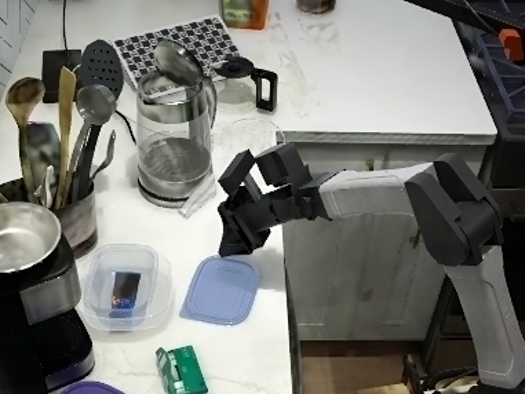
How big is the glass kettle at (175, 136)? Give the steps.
Actual size: about 30.0 cm
Opposite edges: (173, 198), (179, 42)
Apparent size = sqrt((179 - 173)^2 + (198 - 42)^2) = 156 px
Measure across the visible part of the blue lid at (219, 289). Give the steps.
Actual size: about 11.8 cm
Opposite edges: (190, 284), (254, 297)
Apparent size = sqrt((254 - 190)^2 + (297 - 284)^2) = 65 px
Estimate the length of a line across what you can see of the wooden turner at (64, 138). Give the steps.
Actual size: about 22.3 cm
Opposite edges: (62, 194), (68, 68)
Apparent size = sqrt((68 - 62)^2 + (194 - 68)^2) = 126 px
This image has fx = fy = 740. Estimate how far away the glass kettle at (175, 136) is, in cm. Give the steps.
Distance from the camera = focal length * actual size / apparent size = 740 * 30.0 / 156 = 142.3 cm
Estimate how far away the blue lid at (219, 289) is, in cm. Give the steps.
Distance from the camera = focal length * actual size / apparent size = 740 * 11.8 / 65 = 134.3 cm
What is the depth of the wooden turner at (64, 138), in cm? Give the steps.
Distance from the camera = focal length * actual size / apparent size = 740 * 22.3 / 126 = 131.0 cm
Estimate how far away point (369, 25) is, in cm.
201.4
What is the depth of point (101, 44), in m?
1.278
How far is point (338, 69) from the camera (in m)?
1.852
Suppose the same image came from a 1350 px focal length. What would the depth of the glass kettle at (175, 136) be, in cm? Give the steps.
Distance from the camera = focal length * actual size / apparent size = 1350 * 30.0 / 156 = 259.6 cm
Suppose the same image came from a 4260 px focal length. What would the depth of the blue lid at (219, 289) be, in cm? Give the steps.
Distance from the camera = focal length * actual size / apparent size = 4260 * 11.8 / 65 = 773.4 cm
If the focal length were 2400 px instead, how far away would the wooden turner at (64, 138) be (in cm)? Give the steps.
Distance from the camera = focal length * actual size / apparent size = 2400 * 22.3 / 126 = 424.8 cm
